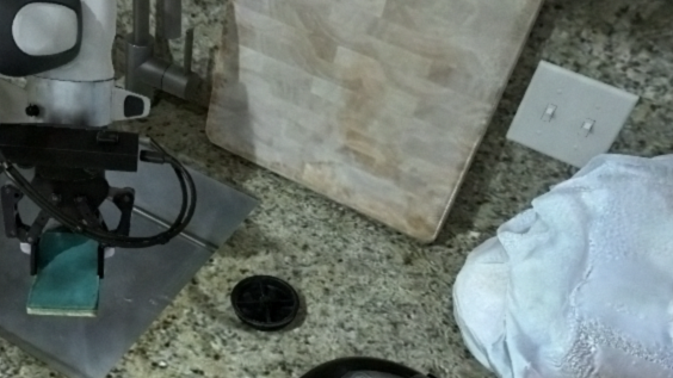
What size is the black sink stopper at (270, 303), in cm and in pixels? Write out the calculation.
Actual size: about 8.1 cm
Opposite edges: (231, 303), (299, 303)
Size in the image = 299 - 231 = 68 px
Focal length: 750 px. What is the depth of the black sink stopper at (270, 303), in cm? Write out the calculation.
Distance from the camera = focal length * actual size / size in the image = 750 * 8.1 / 68 = 89.3 cm
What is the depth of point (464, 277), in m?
0.91
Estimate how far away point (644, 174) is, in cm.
73.1
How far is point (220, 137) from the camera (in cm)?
110.8
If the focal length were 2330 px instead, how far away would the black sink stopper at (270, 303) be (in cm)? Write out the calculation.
Distance from the camera = focal length * actual size / size in the image = 2330 * 8.1 / 68 = 277.5 cm
